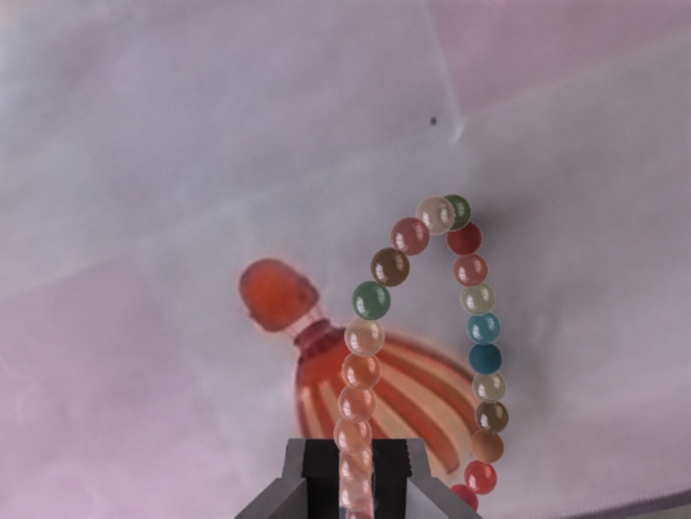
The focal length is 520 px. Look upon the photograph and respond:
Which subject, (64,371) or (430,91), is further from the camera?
(64,371)

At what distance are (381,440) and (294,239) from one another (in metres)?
0.063

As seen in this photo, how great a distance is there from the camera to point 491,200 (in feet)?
0.499

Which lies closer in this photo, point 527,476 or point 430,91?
point 430,91

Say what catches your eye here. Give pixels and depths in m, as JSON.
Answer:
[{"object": "multicoloured bead bracelet", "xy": [363, 364], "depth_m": 0.132}]

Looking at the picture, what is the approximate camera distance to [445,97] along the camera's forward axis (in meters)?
0.142

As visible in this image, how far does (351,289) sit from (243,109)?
62 millimetres

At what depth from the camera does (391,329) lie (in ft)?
0.544

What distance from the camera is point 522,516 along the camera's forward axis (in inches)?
7.60

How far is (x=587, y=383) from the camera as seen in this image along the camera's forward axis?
0.172 m

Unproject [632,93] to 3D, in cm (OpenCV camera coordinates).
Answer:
(7.9, -4.6, 14.2)

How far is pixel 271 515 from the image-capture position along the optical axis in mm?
118

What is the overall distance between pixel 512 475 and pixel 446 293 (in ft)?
0.251

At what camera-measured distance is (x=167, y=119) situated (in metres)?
0.144

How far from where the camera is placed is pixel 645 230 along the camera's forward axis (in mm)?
155

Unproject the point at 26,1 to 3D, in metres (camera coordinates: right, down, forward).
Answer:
(-0.083, -0.067, 0.134)

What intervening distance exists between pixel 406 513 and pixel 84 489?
121 mm
